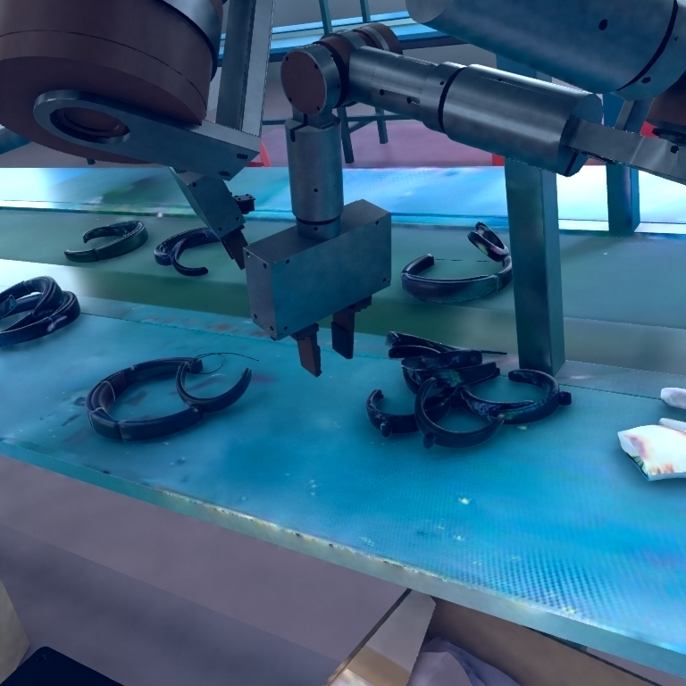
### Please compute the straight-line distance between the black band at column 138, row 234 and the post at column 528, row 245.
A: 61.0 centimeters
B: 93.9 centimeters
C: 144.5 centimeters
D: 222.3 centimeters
B: 93.9 centimeters

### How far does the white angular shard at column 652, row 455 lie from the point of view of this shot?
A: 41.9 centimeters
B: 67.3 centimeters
B: 67.3 centimeters

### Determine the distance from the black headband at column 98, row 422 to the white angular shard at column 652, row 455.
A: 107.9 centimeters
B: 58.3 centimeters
B: 58.3 centimeters

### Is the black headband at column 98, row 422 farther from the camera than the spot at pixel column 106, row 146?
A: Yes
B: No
A: Yes

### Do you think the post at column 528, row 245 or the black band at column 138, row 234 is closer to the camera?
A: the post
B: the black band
A: the post

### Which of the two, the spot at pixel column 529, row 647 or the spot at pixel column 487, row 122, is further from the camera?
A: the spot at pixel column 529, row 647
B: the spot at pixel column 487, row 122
A: the spot at pixel column 529, row 647

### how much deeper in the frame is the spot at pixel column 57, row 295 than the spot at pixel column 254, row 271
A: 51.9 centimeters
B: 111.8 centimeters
A: 51.9 centimeters

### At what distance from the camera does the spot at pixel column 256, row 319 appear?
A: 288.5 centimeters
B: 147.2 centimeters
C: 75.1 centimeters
C: 75.1 centimeters

